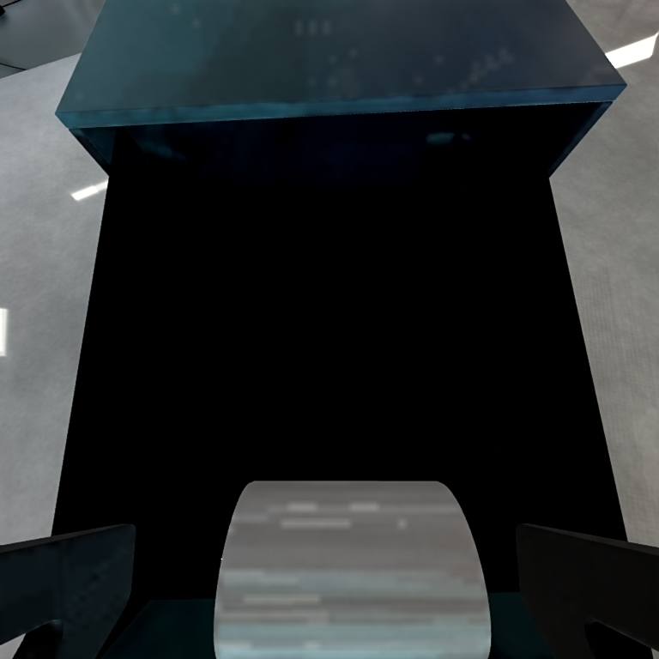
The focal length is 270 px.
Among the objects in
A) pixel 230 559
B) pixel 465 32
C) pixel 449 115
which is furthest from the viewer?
pixel 449 115

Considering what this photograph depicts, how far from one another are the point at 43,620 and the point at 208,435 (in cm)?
6.3

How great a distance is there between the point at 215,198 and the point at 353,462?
0.425ft

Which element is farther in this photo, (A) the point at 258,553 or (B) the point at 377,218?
(B) the point at 377,218

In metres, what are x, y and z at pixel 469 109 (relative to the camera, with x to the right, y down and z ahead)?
(0.073, -0.115, 0.142)

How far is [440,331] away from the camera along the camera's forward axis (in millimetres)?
108

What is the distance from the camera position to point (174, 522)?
0.310 feet

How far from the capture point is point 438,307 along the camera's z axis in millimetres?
110

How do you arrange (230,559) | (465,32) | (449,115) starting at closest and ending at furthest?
(230,559)
(465,32)
(449,115)

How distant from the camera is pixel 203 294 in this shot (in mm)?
111

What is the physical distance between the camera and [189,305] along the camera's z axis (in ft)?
0.36

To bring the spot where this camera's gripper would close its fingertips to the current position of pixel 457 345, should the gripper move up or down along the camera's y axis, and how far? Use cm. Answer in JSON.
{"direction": "up", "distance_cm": 4.0}

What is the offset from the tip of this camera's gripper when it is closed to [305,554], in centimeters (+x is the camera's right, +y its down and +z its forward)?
(-0.5, 0.5, 0.8)

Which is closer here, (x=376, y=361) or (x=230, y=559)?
(x=230, y=559)

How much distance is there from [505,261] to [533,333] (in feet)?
0.09

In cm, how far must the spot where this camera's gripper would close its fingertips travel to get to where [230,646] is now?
2.9

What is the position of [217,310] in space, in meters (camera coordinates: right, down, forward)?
(-0.045, -0.008, 0.110)

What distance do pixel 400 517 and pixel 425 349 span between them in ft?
0.19

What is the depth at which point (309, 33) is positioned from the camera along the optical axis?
0.08 meters

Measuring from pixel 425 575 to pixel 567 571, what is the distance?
29 mm

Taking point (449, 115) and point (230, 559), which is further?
point (449, 115)

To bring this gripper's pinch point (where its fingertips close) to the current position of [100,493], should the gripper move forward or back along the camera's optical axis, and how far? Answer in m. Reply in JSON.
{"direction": "forward", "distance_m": 0.017}

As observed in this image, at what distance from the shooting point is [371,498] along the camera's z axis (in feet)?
0.24

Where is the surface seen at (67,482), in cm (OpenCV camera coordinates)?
(-6.1, 3.6, 6.3)

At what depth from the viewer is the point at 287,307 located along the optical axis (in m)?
0.11

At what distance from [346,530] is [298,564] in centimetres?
1.3

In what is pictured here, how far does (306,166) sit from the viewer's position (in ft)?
0.44
